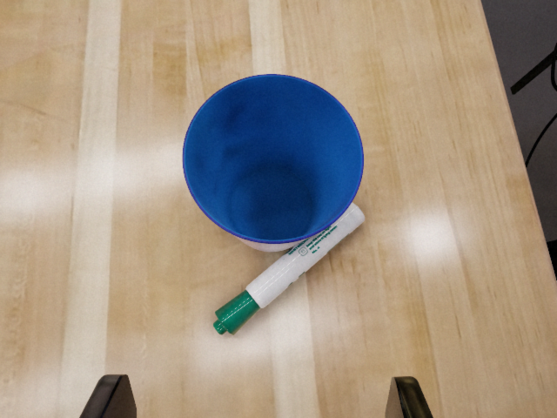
What distance is the blue cup at column 298, row 159 from the camera at (metres)?
Answer: 0.232m, roughly.
Measure the blue cup at column 298, row 159 to the point at column 505, row 209, straight line. Give it in metres.
Answer: ~0.159m
Farther one, the point at column 483, row 104 or the point at column 537, row 302?
Answer: The point at column 483, row 104 sits farther back.
